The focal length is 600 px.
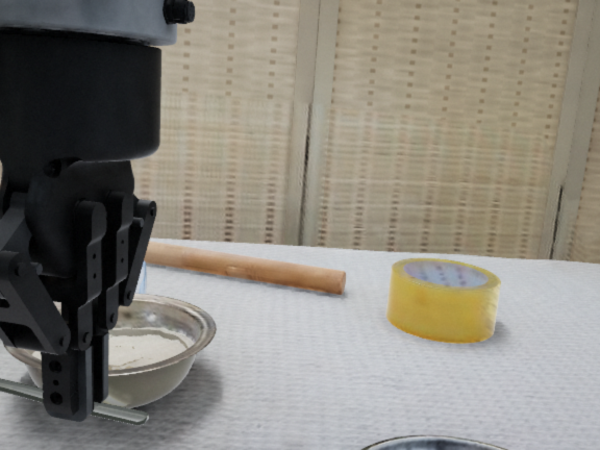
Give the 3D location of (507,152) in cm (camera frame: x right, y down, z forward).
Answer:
(35.2, -12.3, 101.5)

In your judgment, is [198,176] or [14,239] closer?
[14,239]

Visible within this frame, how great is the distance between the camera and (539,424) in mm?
392

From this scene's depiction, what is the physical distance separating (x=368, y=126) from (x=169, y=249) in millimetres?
435

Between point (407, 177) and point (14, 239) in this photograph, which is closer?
point (14, 239)

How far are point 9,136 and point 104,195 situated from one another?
2.16 inches

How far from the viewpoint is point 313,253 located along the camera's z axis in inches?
30.01

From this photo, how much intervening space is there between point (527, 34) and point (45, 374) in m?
0.94

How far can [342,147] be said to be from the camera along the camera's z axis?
95.2 centimetres

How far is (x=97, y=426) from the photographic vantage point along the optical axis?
0.35m

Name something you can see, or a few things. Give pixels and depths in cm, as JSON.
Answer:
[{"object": "brown rod", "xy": [274, 274], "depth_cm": 61.7}]

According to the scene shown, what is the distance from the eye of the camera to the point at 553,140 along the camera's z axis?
1027mm

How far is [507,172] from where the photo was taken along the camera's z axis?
102.3cm

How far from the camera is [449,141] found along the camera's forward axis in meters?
0.99

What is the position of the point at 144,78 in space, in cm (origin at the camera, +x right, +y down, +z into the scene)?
(-6.4, -6.0, 24.3)

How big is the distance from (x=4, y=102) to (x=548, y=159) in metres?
0.98

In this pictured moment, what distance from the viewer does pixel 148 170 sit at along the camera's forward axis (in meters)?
0.89

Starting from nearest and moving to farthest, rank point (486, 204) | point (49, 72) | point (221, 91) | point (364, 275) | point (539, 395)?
point (49, 72)
point (539, 395)
point (364, 275)
point (221, 91)
point (486, 204)
